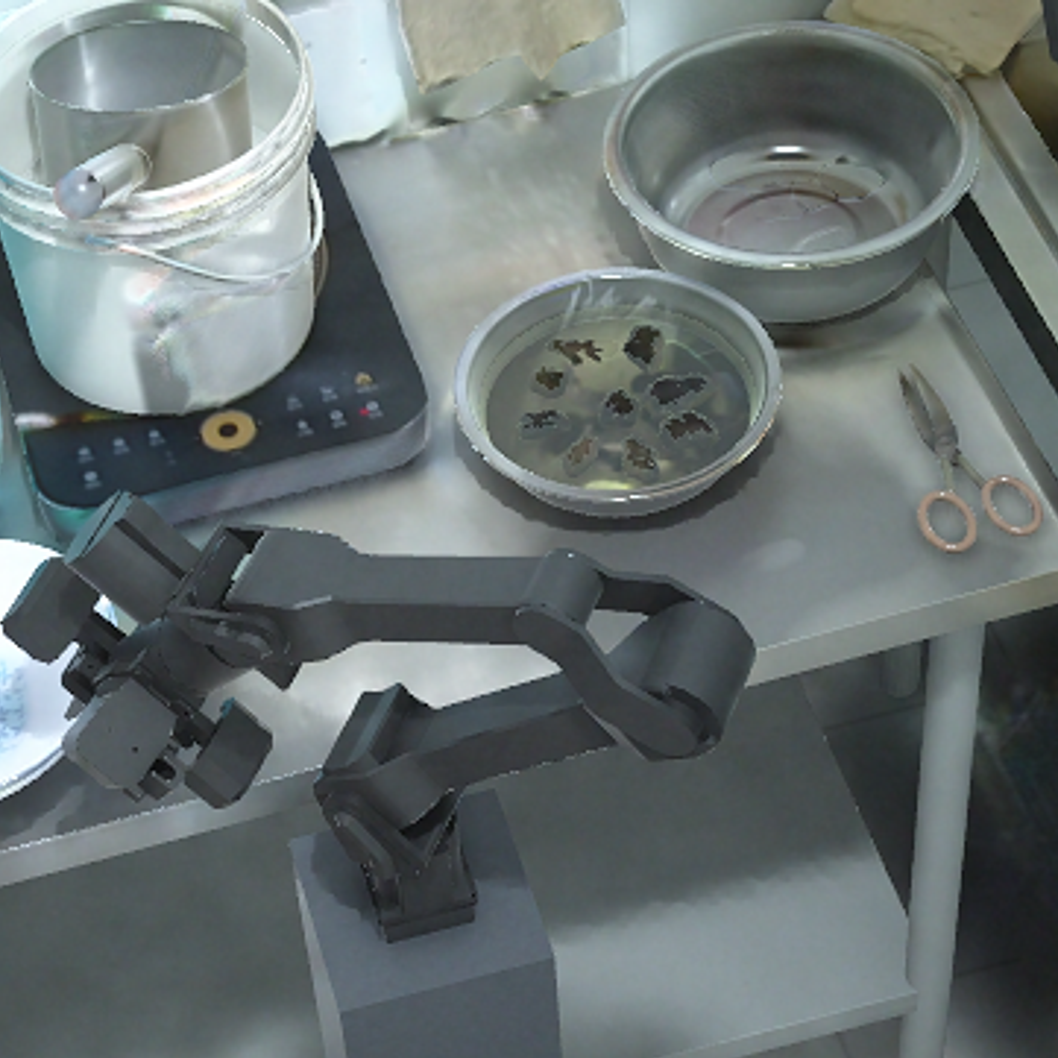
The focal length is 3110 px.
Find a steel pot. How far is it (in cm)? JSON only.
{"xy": [177, 86], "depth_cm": 226.3}
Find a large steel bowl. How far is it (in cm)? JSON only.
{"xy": [772, 121], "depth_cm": 241.4}
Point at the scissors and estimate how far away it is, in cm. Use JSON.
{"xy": [930, 423], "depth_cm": 221.3}
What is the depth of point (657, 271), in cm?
226.1
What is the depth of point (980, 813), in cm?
291.4
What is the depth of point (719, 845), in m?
2.669
